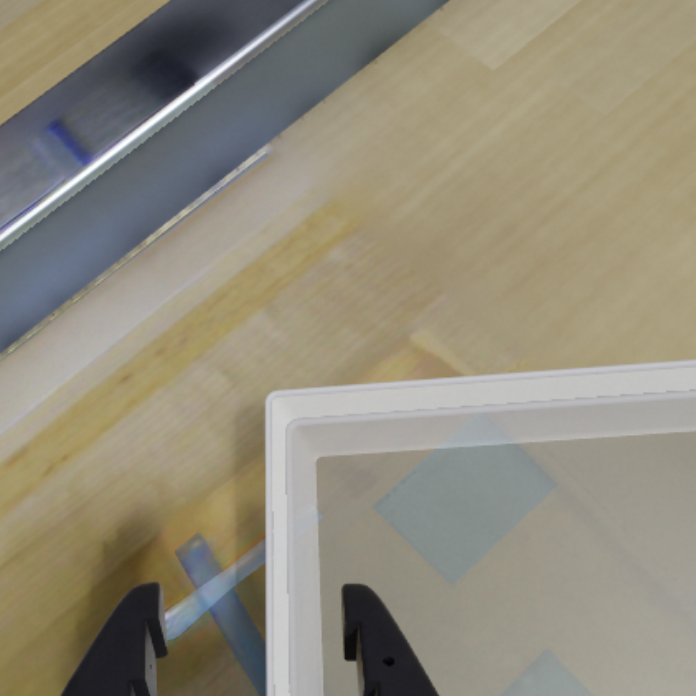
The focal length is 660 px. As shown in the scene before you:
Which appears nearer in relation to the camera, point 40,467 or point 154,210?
point 40,467

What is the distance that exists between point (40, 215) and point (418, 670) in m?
0.204

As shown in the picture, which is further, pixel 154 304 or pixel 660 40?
pixel 660 40

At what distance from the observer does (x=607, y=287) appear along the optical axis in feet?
0.816

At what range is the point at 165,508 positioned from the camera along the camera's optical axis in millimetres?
233

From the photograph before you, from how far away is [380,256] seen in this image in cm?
26.4

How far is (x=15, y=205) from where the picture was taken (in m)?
0.231

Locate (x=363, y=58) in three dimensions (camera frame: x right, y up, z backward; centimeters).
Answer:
(0.6, 12.8, -29.6)

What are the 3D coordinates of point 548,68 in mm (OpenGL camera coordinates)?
(85, 119, -291)

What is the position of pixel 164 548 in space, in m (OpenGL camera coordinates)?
(-0.065, -0.070, -0.228)

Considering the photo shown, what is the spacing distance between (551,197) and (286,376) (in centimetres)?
12.5

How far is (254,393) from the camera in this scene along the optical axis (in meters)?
0.247

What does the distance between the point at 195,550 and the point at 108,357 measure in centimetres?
8.6

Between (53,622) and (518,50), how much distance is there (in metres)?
0.295

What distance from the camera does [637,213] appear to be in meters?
0.259

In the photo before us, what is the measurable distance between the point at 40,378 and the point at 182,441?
0.069m

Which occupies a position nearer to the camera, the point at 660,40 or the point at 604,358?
the point at 604,358

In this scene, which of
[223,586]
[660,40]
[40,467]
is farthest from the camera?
[660,40]

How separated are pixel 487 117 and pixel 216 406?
6.48 inches

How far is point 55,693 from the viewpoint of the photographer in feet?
0.697

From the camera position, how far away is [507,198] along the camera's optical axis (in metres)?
0.268

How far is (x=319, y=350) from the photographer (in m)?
0.251

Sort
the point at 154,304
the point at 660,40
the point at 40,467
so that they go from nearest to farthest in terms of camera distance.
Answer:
the point at 40,467, the point at 154,304, the point at 660,40
